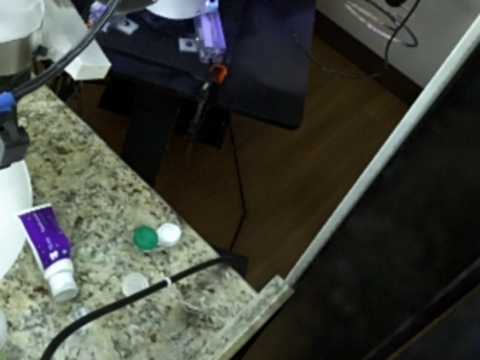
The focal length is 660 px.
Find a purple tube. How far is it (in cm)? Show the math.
Position in the image: (57, 246)
Endpoints: (31, 248), (63, 233)
Span in the image = √((63 - 31)² + (248 - 233)²) = 35 px
Real span ≈ 4.3 cm
Distance = focal length × real span / span in the image = 660 × 4.3 / 35 = 81.1 cm
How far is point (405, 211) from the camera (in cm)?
66.5
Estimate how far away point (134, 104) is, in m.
1.377
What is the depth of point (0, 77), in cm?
64.8
